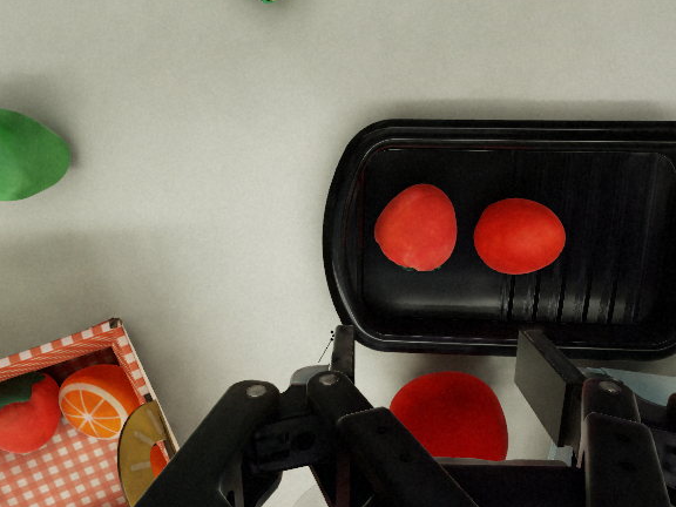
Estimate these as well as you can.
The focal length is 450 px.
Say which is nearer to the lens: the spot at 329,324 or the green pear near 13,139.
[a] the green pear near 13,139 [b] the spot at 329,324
a
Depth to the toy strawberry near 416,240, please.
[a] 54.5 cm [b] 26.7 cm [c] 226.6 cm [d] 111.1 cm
b
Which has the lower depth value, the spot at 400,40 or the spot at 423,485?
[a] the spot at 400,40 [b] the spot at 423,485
b
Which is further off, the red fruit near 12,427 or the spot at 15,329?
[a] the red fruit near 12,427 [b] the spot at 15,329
b
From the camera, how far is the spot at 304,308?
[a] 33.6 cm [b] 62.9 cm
a
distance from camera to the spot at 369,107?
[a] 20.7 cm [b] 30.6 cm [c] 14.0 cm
b
